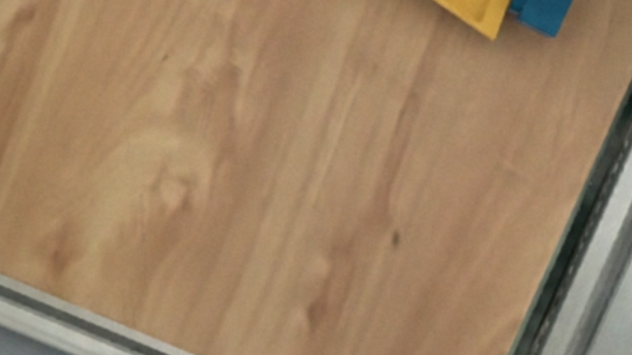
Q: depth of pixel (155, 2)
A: The depth is 0.459 meters.
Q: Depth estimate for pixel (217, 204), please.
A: That's 0.467 meters.
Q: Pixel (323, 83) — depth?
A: Somewhere near 0.456 meters.
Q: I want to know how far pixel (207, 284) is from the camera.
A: I'd say 0.472 meters.
